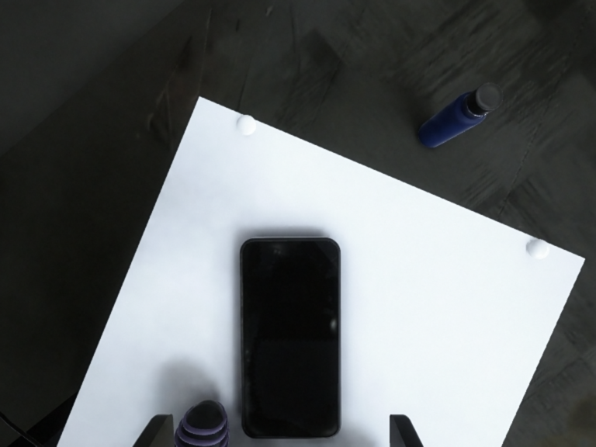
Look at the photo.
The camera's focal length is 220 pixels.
In image terms, is the surface at column 469, row 261 left of the end effector?
(A) Yes (B) No
-> (B) No
In image terms, is the surface at column 469, row 226 left of the end effector?
(A) Yes (B) No
-> (B) No
Teleop check — nudging the hand 12 cm forward, would it still be short of the surface at column 469, row 226?
(A) No (B) Yes
-> (A) No
Euclidean distance, fingertips → the surface at column 278, row 285?
(A) 46.2 cm (B) 12.2 cm (C) 6.3 cm (D) 23.7 cm
-> (C) 6.3 cm
